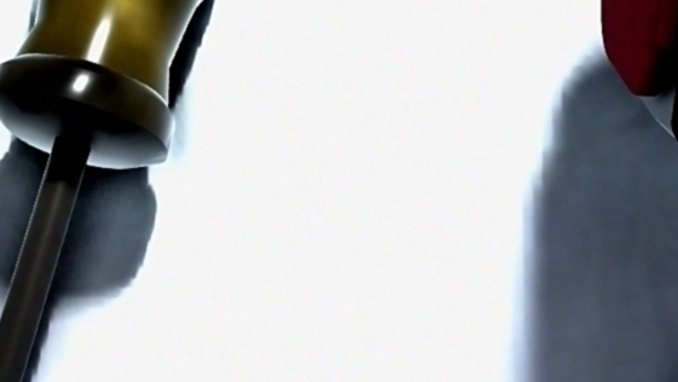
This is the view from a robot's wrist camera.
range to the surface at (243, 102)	189 mm.
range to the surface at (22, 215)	182 mm.
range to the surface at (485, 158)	190 mm.
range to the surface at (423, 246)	186 mm.
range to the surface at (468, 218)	187 mm.
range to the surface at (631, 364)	184 mm.
